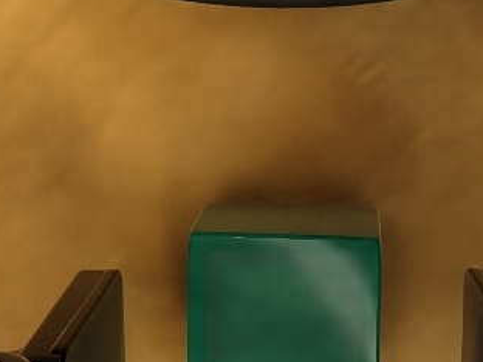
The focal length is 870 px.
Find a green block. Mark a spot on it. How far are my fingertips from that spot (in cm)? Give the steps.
Where the fingertips would meet: at (292, 322), depth ≈ 14.3 cm
Green block: at (307, 266), depth ≈ 15.0 cm
Forward = object depth - fingertip depth = 15.0 - 14.3 = 0.7 cm
Right of the fingertips ≈ 0.3 cm
Down from the fingertips ≈ -0.8 cm
Straight-line distance = √(forward² + right² + down²) = √(0.7² + 0.3² + (-0.8)²) = 1.1 cm
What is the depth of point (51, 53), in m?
0.17
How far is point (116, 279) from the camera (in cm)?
13.3
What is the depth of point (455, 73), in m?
0.17
